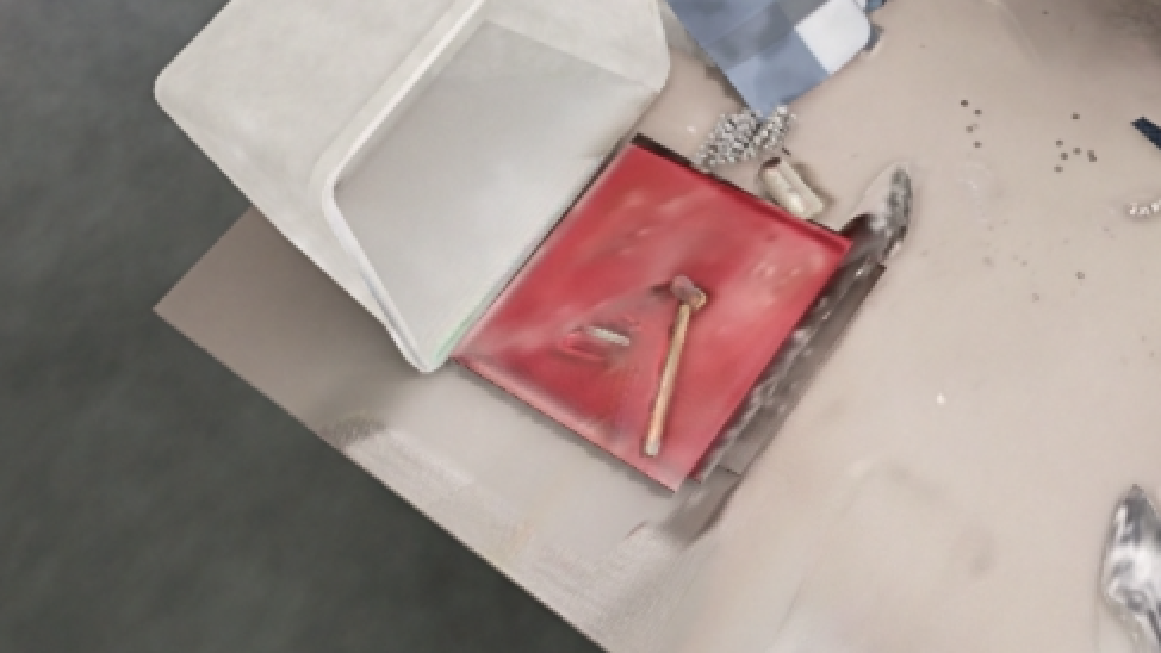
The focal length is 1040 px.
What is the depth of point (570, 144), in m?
1.810
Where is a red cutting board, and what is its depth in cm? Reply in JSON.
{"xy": [661, 241], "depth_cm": 168.4}
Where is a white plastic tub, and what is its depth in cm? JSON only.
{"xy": [354, 60], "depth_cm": 134.8}
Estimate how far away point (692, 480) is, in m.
1.560
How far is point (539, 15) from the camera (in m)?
1.901
